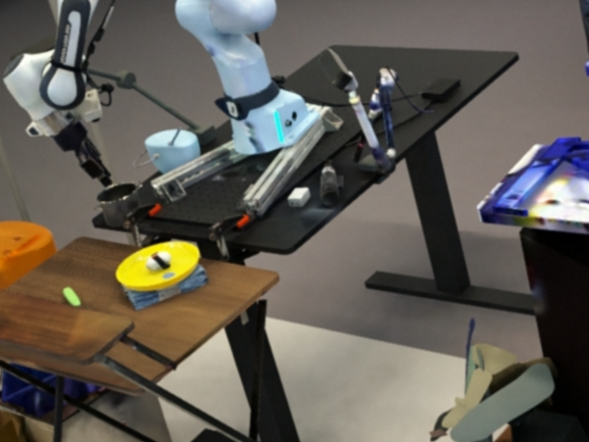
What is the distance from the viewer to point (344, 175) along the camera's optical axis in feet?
11.660

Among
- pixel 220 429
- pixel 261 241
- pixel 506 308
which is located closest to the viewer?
pixel 220 429

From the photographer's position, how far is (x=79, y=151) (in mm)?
3557

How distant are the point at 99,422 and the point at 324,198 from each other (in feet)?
2.948

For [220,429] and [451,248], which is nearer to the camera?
[220,429]

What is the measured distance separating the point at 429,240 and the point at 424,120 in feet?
2.157

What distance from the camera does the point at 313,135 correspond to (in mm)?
3720

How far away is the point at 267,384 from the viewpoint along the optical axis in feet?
12.224

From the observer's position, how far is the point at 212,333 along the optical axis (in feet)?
10.330

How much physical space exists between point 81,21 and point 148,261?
52.9cm

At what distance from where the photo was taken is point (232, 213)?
349.4cm

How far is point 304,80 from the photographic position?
4.134 m

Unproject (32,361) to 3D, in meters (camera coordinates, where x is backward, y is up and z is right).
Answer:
(-3.214, -0.286, -0.535)

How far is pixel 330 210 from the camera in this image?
3416 millimetres

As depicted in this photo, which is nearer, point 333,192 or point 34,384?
point 333,192

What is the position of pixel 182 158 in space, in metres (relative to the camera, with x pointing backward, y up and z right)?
(-3.705, 0.148, -0.263)

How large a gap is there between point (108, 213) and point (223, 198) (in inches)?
10.53
